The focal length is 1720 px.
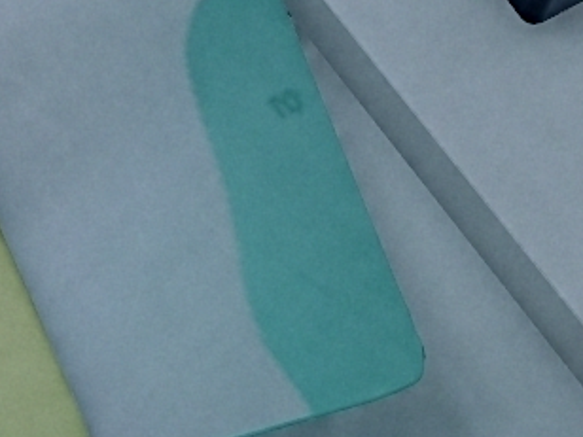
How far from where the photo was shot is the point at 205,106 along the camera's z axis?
514 millimetres

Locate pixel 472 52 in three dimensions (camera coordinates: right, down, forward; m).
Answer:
(0.055, -0.051, 0.526)

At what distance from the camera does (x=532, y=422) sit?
20.23 inches

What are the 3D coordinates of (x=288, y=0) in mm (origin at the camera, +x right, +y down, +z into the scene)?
(-1, -70, 552)

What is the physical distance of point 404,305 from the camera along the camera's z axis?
1.587ft

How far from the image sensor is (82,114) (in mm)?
514

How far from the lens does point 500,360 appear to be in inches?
20.49

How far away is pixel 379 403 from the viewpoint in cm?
51.1

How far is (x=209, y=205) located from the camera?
501mm

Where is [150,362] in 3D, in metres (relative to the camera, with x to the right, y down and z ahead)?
(-0.040, 0.041, 0.486)

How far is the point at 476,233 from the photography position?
52.5 centimetres

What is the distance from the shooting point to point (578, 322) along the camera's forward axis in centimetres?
49.7
